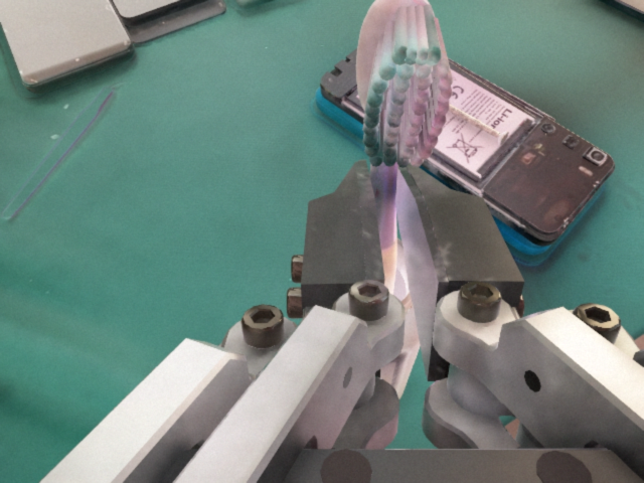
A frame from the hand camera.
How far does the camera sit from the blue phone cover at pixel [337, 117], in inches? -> I'd say 13 inches.
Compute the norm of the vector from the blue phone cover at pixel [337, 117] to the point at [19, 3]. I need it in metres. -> The distance is about 0.25 metres.
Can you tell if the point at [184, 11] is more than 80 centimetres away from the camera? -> No.
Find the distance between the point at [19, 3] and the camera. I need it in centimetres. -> Looks like 38 centimetres.
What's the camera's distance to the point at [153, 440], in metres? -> 0.04 metres from the camera.
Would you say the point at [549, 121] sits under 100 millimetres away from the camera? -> No.
